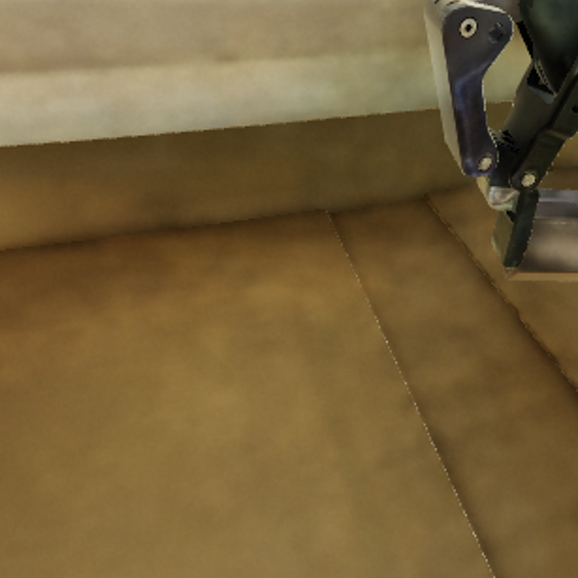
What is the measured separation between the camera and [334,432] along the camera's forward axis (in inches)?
8.36

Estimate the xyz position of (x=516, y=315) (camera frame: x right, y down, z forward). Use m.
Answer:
(0.122, 0.013, 0.254)

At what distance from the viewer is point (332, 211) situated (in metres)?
0.337

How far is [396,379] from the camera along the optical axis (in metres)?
0.227

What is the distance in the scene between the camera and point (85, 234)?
32.1cm

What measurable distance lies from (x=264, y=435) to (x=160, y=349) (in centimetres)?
6.8

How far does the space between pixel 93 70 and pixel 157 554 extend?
175 mm

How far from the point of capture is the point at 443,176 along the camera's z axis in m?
0.336

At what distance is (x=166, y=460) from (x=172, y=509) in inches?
0.74

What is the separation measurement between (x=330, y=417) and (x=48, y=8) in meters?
0.192

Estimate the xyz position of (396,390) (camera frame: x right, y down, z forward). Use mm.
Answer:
(49, 42, 223)

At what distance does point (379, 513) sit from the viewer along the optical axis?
0.615 ft

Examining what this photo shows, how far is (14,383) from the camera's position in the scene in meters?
0.248

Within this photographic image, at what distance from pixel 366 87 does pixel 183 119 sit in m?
0.084

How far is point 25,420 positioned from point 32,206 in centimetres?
12.4

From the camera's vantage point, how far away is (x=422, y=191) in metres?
0.340

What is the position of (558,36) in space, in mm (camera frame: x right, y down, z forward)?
(84, -78, 133)

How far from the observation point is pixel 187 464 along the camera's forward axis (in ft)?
0.691
